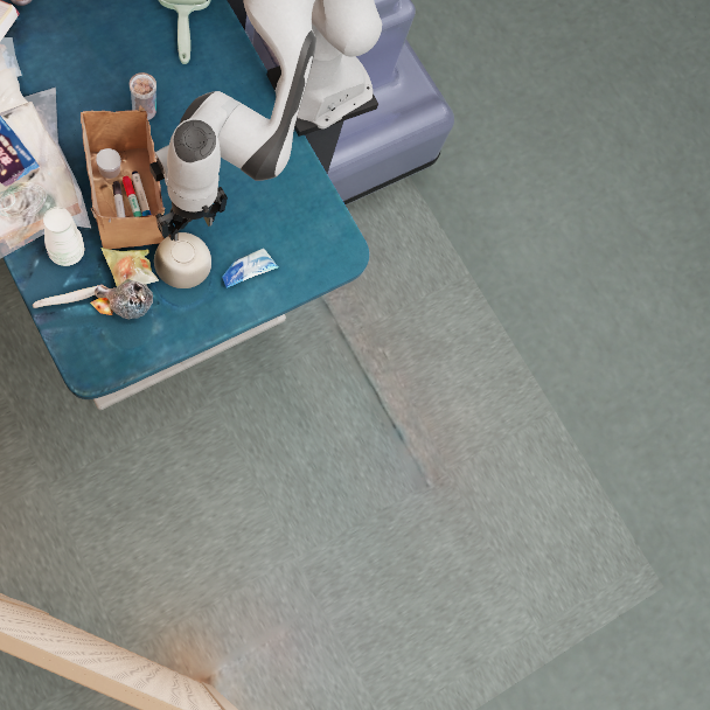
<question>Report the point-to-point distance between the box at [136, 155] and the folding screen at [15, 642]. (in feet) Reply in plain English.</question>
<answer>About 4.6 ft apart.</answer>
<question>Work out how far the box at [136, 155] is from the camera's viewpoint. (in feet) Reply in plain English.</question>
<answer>Depth: 6.7 ft.</answer>
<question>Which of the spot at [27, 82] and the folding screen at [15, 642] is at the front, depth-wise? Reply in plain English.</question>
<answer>That's the folding screen at [15, 642].</answer>
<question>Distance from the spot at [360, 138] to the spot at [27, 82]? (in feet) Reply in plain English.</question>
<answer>Roughly 2.9 ft.</answer>
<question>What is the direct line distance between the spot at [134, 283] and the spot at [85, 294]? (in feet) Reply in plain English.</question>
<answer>I get 0.3 ft.</answer>
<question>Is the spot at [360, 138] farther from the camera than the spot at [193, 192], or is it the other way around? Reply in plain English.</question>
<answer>The spot at [360, 138], I'd say.</answer>
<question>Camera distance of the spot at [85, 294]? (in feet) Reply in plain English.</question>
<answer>6.3 ft.</answer>
